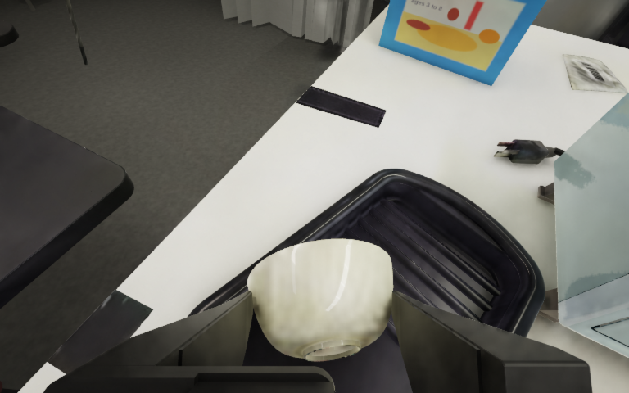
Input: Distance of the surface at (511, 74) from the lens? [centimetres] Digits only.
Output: 46.8
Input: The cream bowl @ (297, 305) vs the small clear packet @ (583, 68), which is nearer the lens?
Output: cream bowl
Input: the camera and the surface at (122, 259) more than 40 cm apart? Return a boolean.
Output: True
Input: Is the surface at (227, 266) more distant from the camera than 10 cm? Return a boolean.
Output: True
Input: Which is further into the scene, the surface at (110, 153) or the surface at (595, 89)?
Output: surface at (110, 153)
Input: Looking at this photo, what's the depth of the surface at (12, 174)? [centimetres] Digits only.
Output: 23.0
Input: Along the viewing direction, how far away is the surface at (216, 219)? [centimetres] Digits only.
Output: 24.3
